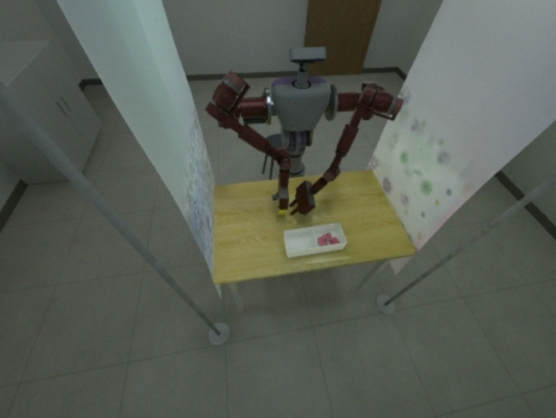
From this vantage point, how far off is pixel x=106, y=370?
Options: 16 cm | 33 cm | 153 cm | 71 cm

153 cm

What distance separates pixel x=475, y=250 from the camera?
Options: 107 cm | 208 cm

208 cm

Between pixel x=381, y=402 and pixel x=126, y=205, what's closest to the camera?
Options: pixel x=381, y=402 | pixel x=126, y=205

pixel x=381, y=402

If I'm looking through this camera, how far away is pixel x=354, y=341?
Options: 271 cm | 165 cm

165 cm

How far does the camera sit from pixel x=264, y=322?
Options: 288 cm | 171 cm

171 cm

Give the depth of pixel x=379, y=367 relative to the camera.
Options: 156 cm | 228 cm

156 cm

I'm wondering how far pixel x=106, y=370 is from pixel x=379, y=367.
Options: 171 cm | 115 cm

171 cm

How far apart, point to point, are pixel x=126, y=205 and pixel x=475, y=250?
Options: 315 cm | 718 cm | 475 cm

315 cm

